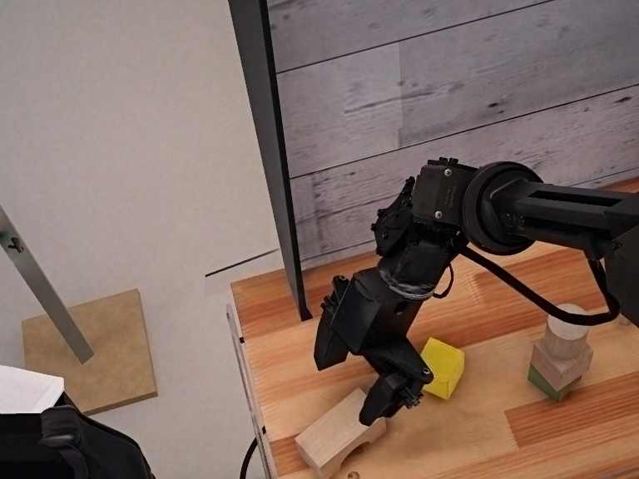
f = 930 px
Prompt: From where this photo was taken, how far away is pixel <467, 342> (centimetres)? A rough figure will do. Number only.
Response: 73

Prompt: What is the true 3D distance from the wooden block near <317, 439> to the wooden cube near <557, 375> (centimetres)? A rough figure will do. Number only.
Response: 17

Prompt: Depth estimate for the wooden block near <317, 439>, please. (in centimetres) A rough figure will do. Number only.
Response: 66

